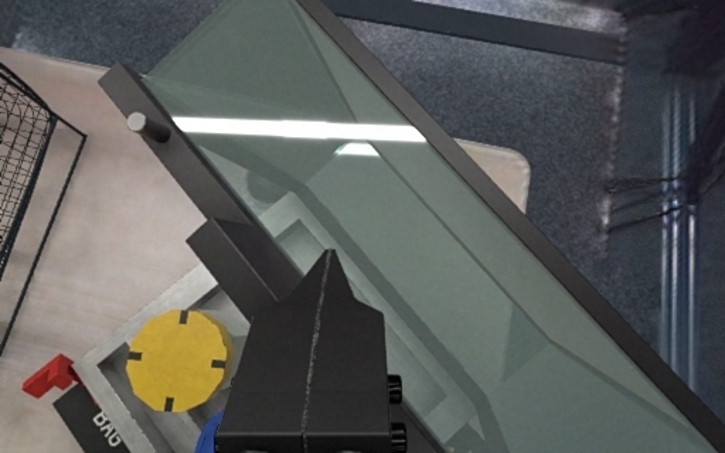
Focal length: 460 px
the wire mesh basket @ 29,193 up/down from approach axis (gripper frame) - Down: 11 cm
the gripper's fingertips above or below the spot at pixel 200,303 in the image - Above
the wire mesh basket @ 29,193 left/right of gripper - Left
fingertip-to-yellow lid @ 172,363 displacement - Left: 11 cm; down: 15 cm; forward: 10 cm
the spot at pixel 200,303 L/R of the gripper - Left
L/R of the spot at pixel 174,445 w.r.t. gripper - Left
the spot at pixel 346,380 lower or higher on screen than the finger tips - Lower
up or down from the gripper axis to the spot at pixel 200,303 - Down
